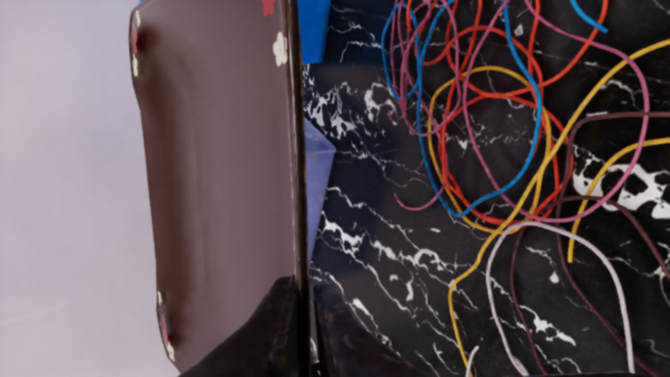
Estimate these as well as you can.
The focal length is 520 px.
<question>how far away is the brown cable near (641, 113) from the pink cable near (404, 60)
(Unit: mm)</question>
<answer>approximately 126 mm</answer>
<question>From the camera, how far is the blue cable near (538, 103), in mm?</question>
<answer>approximately 267 mm</answer>
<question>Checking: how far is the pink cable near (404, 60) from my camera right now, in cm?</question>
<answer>approximately 29.5 cm</answer>
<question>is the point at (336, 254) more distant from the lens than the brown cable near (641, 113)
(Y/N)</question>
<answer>Y</answer>
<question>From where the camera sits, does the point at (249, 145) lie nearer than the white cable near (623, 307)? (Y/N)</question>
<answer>Y</answer>
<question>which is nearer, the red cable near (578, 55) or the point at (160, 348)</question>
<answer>the red cable near (578, 55)</answer>
